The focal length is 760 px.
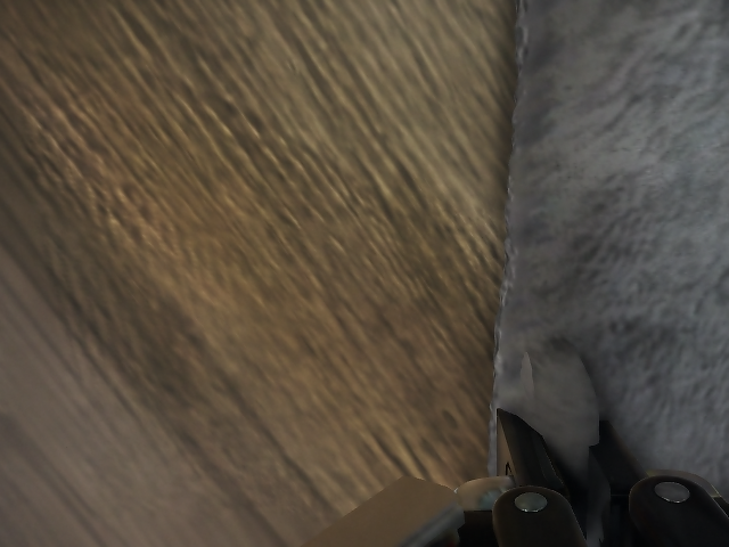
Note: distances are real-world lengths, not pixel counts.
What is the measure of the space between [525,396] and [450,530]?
47 millimetres

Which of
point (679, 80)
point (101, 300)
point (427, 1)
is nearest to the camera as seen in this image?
point (679, 80)

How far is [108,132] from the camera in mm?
167

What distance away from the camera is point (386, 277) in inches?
6.72

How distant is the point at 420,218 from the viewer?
0.548ft

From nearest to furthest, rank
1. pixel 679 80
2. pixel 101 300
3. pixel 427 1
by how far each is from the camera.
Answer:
pixel 679 80, pixel 427 1, pixel 101 300

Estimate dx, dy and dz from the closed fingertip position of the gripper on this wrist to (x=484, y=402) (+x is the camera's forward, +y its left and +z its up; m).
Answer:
(0.012, 0.010, 0.008)

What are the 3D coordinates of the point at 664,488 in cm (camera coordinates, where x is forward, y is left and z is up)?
(11.9, -4.7, -3.4)

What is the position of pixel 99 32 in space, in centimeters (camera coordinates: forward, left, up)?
(16.2, 5.6, 5.1)

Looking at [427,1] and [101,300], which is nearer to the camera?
[427,1]

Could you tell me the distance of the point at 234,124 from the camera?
164mm

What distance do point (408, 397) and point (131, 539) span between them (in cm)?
8.0

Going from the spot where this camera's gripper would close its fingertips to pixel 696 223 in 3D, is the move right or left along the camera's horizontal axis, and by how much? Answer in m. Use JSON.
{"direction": "right", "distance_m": 0.026}

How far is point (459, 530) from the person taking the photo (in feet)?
0.398

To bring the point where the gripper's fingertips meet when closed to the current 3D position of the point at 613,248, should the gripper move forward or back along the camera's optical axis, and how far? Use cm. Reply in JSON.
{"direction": "back", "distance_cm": 1.9}

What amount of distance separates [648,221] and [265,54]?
85 mm

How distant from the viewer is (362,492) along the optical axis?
0.184m

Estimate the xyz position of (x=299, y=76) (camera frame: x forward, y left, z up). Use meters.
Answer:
(0.161, 0.014, 0.042)

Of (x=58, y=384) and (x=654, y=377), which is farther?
(x=58, y=384)

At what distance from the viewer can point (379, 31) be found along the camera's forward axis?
158mm

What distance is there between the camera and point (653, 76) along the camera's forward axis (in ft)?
0.439

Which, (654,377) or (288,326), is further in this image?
(288,326)

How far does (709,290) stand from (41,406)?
0.152 meters

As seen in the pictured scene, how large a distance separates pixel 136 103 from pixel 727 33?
116mm

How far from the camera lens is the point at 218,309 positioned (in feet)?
0.574

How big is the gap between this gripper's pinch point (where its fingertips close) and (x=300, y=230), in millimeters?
71
